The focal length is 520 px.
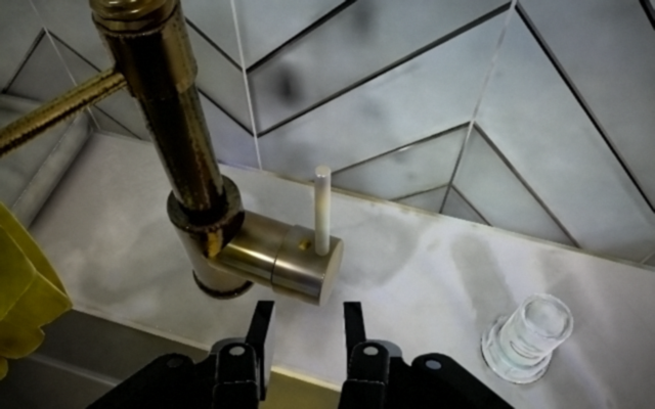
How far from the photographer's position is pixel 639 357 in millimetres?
346

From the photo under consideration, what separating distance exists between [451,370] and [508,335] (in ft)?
0.609

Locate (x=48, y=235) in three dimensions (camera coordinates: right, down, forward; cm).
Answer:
(-21.3, 2.4, 39.5)

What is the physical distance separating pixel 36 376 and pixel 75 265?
0.268 meters

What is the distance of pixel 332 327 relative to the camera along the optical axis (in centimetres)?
35.6

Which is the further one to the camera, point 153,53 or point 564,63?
point 564,63

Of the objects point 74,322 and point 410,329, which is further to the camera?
point 74,322

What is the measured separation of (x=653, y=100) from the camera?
0.268 meters

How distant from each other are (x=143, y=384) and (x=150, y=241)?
0.261m

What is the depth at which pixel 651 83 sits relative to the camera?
0.261 metres

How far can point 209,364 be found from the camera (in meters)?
0.165

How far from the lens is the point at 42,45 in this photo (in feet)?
1.245

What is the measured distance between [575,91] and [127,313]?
317mm

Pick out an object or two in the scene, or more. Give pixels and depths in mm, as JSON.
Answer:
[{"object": "faucet", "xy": [161, 72], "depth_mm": 202}]

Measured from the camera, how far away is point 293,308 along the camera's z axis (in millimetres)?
364

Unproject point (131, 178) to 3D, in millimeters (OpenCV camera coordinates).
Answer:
(-161, -21, 425)

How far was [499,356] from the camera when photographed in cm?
33.0

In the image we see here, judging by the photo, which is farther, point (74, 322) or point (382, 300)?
point (74, 322)
